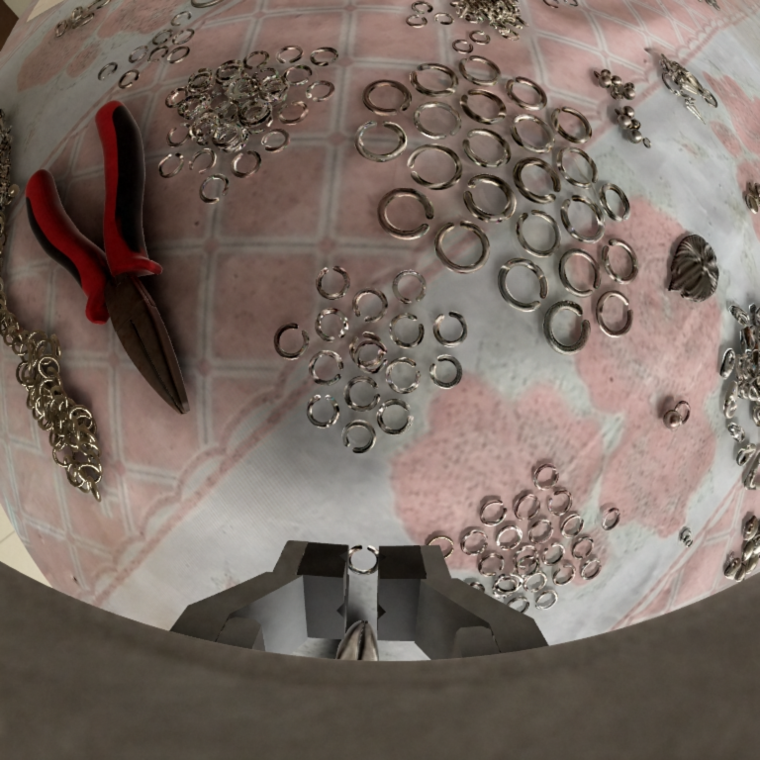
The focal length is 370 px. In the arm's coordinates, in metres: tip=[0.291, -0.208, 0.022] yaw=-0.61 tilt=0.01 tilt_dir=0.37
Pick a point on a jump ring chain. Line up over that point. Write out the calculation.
Jump ring chain: pixel (54, 417)
Spot straight below the gripper: (365, 532)
Offset right in the image ≈ -0.111 m
Offset up in the image ≈ 0.028 m
Image right, in the arm's axes = (cos(yaw), sin(yaw)) = (cos(-0.61), sin(-0.61)) = (0.820, -0.573)
Image up, in the arm's axes = (-sin(yaw), cos(yaw)) = (0.573, 0.820)
Move = offset right × image right + offset up × image up = -0.111 × (0.820, -0.573) + 0.028 × (0.573, 0.820) = (-0.075, 0.087) m
Goal = tip + move = (0.291, -0.208) + (-0.075, 0.087) = (0.216, -0.121) m
Distance to move = √((-0.075)² + 0.087²) = 0.115 m
Lined up to begin with (within 0.02 m)? 0.115 ≥ 0.02, so no
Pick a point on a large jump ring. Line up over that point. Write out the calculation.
Large jump ring: pixel (439, 255)
Spot straight below the gripper: (365, 532)
Offset right in the image ≈ 0.018 m
Offset up in the image ≈ 0.080 m
Image right, in the arm's axes = (cos(yaw), sin(yaw)) = (cos(-0.61), sin(-0.61)) = (0.820, -0.573)
Image up, in the arm's axes = (-sin(yaw), cos(yaw)) = (0.573, 0.820)
Move = offset right × image right + offset up × image up = 0.018 × (0.820, -0.573) + 0.080 × (0.573, 0.820) = (0.061, 0.055) m
Goal = tip + move = (0.291, -0.208) + (0.061, 0.055) = (0.352, -0.153) m
Distance to move = √(0.061² + 0.055²) = 0.082 m
Lined up to begin with (within 0.02 m)? 0.082 ≥ 0.02, so no
